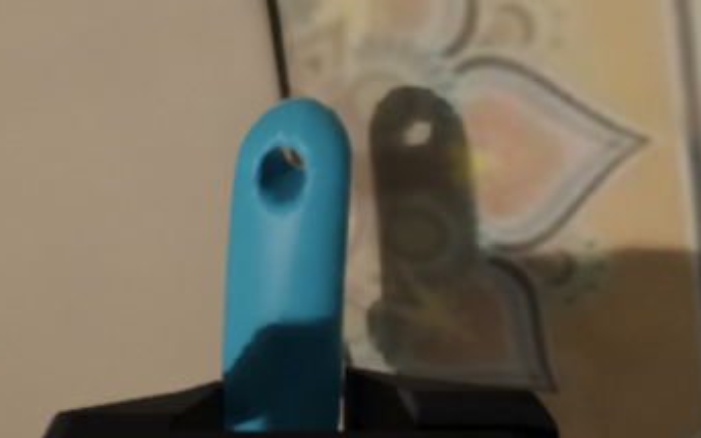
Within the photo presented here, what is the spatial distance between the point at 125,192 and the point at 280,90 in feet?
0.205

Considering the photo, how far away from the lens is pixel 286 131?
167 millimetres

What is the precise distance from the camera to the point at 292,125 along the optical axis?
0.167 metres

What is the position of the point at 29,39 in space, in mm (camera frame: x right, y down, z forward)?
(-92, -51, 228)

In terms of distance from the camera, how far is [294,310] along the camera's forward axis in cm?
16.9

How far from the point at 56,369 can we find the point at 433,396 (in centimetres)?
21.6

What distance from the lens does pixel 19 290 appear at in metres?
0.283

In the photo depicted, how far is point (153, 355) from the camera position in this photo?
287 millimetres

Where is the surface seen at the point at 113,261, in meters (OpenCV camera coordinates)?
(-0.078, 0.014, 0.268)

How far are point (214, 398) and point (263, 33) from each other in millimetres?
100

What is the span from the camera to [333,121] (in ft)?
0.558

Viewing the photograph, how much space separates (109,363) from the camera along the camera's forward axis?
29.4 cm

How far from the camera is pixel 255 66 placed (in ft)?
0.729

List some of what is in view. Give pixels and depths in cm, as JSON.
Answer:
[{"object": "blue lint roller", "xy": [267, 357], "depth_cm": 17.2}]
